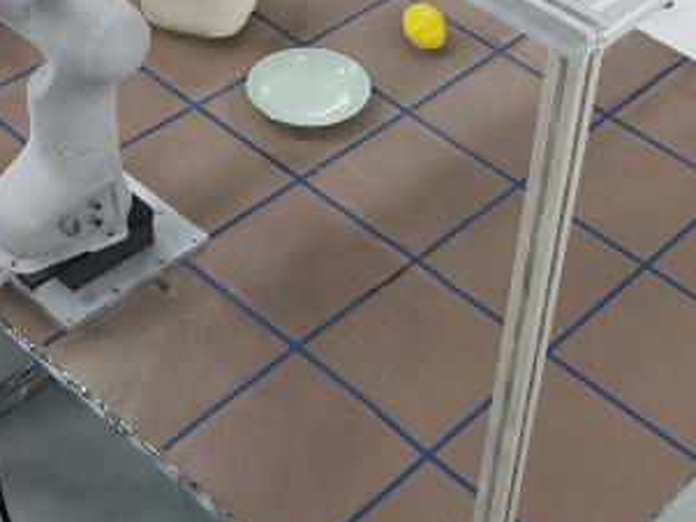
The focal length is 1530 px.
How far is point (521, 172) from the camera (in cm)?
239.3
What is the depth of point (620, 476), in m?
1.95
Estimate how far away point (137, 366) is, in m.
2.02
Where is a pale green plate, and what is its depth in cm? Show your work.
Position in the image: (301, 75)
Edge pixels: (247, 87), (369, 87)
Span in pixels = 369 - 247 = 122 px
Actual span ≈ 19.8 cm
Distance = focal length × actual span / span in pixels = 1530 × 19.8 / 122 = 248.3 cm
